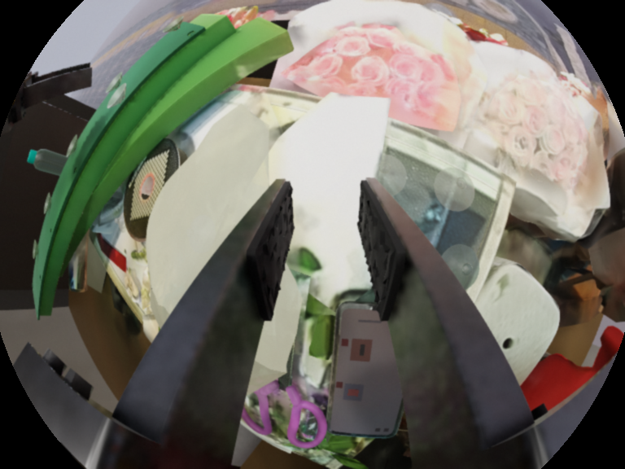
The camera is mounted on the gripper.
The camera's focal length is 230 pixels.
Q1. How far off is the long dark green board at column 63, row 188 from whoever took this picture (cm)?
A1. 20.5 cm

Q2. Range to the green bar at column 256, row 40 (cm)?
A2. 21.1 cm

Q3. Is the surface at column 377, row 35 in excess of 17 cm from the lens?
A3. Yes

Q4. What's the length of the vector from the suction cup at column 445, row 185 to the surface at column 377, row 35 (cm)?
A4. 39.2 cm

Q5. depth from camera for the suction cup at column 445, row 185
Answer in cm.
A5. 17.4 cm

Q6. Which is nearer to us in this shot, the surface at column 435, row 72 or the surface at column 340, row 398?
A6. The surface at column 340, row 398

